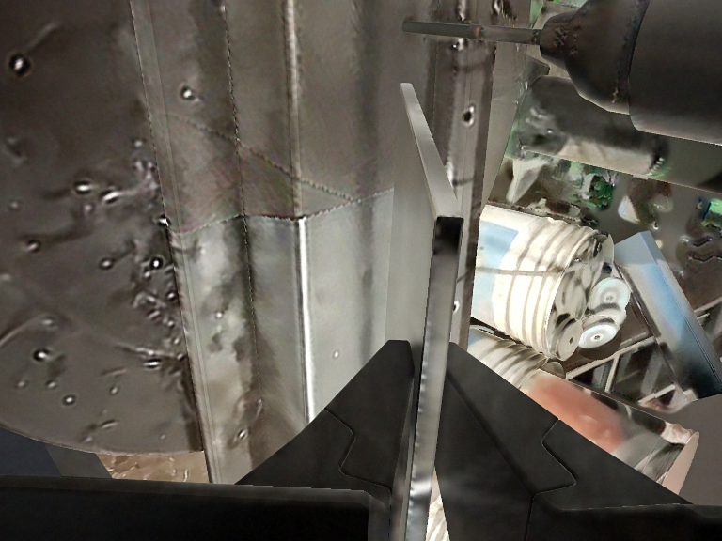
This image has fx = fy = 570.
Q1. What's the camera's distance to the surface at 185,126 in centimeters? Format: JSON
A1. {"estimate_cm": 20.3}

Q2. What distance is the surface at 299,172 from the camera at in centimeters? Format: JSON
A2. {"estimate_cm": 20.1}

Q3. What's the distance to the surface at 243,525 from the camera position in centimeters? Format: JSON
A3. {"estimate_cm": 3.4}

Q4. Compute the depth of the surface at 239,93 in camera coordinates. [centimeters] Format: JSON
A4. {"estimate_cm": 20.9}

Q5. I need the actual distance from the surface at 286,304 to the surface at 299,172, not the on-screen one. [centimeters] Format: JSON
A5. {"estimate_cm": 5.9}

Q6. The surface at 541,431 is how far from the camera in centimeters? Format: JSON
A6. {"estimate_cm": 7.0}

Q7. At what distance from the camera does the surface at 485,422 appear in centimeters? Format: JSON
A7. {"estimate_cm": 7.2}

Q8. the depth at the surface at 286,304 in centimeters? Format: JSON
A8. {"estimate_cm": 23.3}

